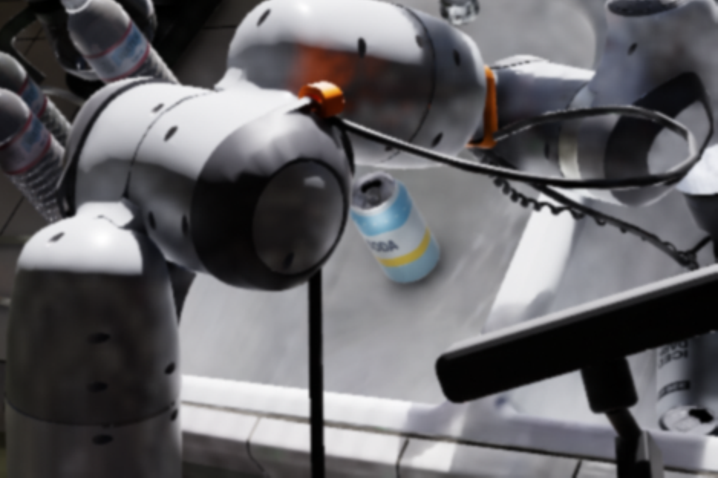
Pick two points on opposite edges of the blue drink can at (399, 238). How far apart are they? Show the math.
Real size ≈ 12.8 cm
Endpoints: (362, 176), (423, 276)
Size in pixels = √((423 - 362)² + (276 - 176)²) = 117 px
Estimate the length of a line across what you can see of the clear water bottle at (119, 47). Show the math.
Real size ≈ 6.1 cm
Endpoints: (93, 68), (140, 32)
Size in pixels = √((140 - 93)² + (68 - 32)²) = 59 px
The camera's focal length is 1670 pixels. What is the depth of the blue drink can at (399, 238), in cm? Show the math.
Depth = focal length · real size / size in pixels = 1670 · 12.8 / 117 = 182.7 cm
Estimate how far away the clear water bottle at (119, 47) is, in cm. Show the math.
Depth = focal length · real size / size in pixels = 1670 · 6.1 / 59 = 172.7 cm
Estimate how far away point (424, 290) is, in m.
1.794
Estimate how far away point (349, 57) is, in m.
1.048
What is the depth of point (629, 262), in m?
1.492
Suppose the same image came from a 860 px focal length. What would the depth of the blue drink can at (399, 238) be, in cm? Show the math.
Depth = focal length · real size / size in pixels = 860 · 12.8 / 117 = 94.1 cm
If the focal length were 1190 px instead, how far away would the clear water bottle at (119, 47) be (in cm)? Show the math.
Depth = focal length · real size / size in pixels = 1190 · 6.1 / 59 = 123.0 cm
